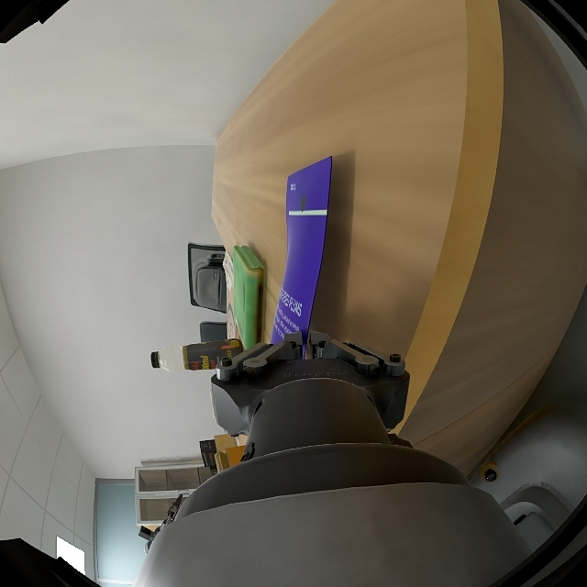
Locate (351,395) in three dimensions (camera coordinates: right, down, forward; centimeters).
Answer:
(1.8, 3.2, 8.0)

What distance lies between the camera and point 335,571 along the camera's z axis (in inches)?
0.60

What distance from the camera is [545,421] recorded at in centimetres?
39.3

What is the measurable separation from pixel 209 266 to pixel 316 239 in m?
1.362

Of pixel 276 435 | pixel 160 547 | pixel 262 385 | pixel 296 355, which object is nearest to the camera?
pixel 160 547

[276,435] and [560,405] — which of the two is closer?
[276,435]

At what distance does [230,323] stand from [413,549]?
2.780 feet

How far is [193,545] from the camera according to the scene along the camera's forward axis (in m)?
0.021

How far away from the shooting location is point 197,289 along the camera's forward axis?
5.004ft

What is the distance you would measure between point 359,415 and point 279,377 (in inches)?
2.21

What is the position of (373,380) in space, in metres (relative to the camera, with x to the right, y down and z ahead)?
(0.035, 0.038, 0.112)

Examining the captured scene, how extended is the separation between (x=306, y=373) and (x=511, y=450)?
28.53 inches

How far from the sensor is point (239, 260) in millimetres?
467

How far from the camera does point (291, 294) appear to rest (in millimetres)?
242

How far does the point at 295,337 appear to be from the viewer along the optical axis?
0.185 meters

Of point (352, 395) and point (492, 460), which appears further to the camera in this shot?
point (492, 460)

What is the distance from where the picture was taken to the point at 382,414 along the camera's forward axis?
0.325 feet

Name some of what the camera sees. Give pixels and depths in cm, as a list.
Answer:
- plastic bottle (175, 364): 57.4 cm
- box (206, 453): 102.0 cm
- green folded cloth (249, 304): 42.9 cm
- purple package (303, 287): 22.2 cm
